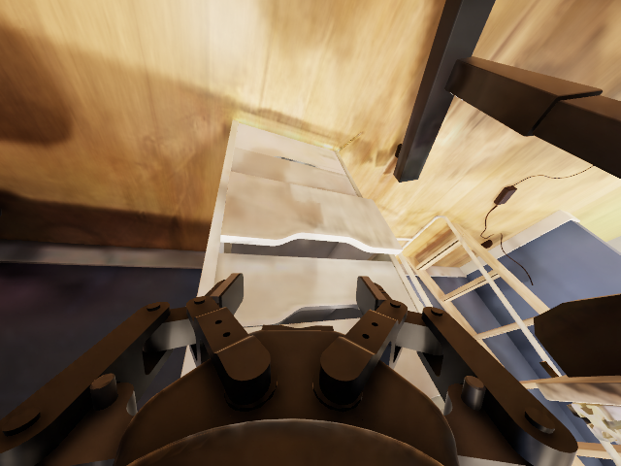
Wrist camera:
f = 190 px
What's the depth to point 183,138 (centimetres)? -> about 60.1 centimetres
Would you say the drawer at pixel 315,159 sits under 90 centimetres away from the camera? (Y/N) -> Y
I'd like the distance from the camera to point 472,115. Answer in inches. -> about 27.6 inches
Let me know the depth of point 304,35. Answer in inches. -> about 18.6 inches
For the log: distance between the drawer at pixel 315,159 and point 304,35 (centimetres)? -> about 28.7 centimetres
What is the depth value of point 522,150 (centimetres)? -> about 87.1 centimetres
